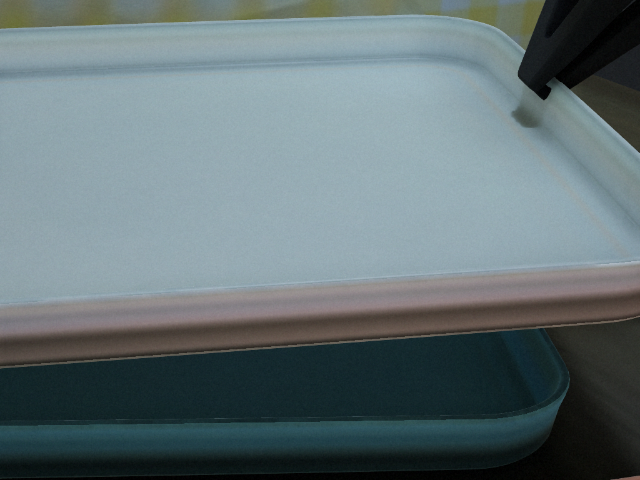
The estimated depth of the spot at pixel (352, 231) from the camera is 32 centimetres.
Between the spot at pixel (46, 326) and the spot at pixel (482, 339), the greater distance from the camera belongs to the spot at pixel (482, 339).
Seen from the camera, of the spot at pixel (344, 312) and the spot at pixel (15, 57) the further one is the spot at pixel (15, 57).
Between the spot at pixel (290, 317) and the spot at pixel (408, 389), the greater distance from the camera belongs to the spot at pixel (408, 389).
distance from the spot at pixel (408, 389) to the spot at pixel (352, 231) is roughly 6 centimetres
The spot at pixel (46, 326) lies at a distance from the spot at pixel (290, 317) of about 5 centimetres.
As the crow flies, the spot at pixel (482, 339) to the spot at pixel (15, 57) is 19 centimetres.
